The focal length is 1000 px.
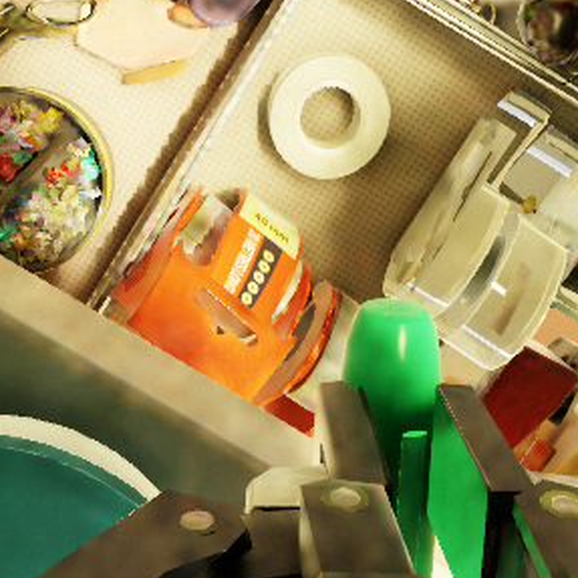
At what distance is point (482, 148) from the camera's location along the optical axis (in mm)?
360

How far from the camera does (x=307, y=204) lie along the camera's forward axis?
0.451 m

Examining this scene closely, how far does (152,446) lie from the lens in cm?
25.9

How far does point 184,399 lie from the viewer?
269 millimetres

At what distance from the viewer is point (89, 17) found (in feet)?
1.342

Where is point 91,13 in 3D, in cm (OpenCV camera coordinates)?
(-8.3, -11.6, 40.9)

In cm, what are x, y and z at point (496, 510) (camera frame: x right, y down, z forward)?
(2.7, 2.9, 13.6)

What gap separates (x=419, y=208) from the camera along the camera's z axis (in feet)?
1.492

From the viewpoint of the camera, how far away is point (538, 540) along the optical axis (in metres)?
0.120

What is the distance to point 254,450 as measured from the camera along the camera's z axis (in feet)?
0.879

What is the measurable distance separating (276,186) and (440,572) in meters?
0.215

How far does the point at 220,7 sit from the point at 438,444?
10.88 inches

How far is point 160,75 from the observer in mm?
419

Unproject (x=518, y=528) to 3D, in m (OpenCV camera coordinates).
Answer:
(0.028, 0.030, 0.130)

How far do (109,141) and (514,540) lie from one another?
1.114 feet
